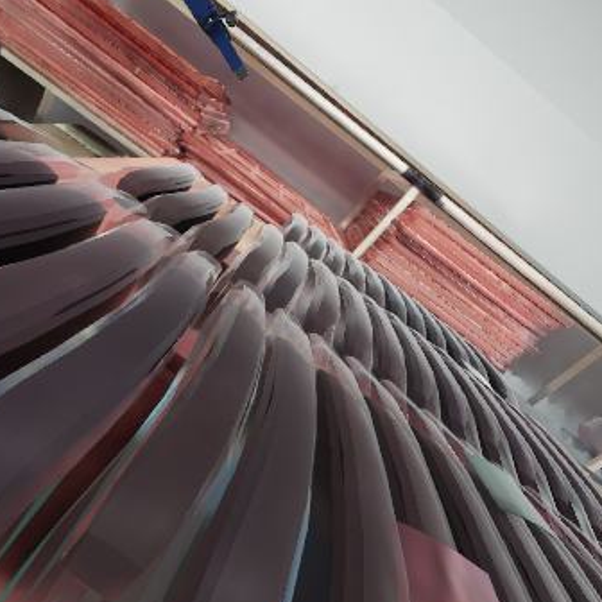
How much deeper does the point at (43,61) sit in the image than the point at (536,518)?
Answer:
Roughly 62.9 centimeters.
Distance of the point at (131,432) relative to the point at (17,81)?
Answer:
Roughly 159.1 centimeters.
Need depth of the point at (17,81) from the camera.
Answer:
Roughly 100.0 centimeters.
